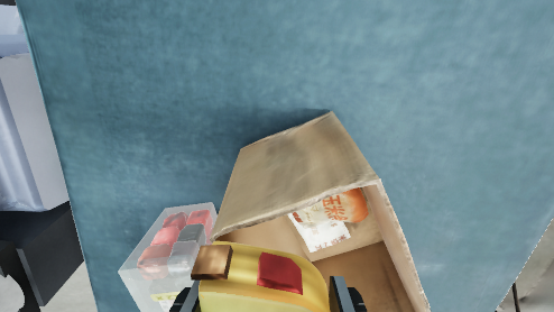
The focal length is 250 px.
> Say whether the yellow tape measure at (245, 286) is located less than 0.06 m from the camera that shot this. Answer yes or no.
no
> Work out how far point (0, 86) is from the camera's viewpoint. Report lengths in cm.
37.0 cm
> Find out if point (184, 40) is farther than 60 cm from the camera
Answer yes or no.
no
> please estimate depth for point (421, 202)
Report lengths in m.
0.371 m
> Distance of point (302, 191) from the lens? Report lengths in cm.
19.5 cm
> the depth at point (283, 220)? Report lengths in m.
0.375 m
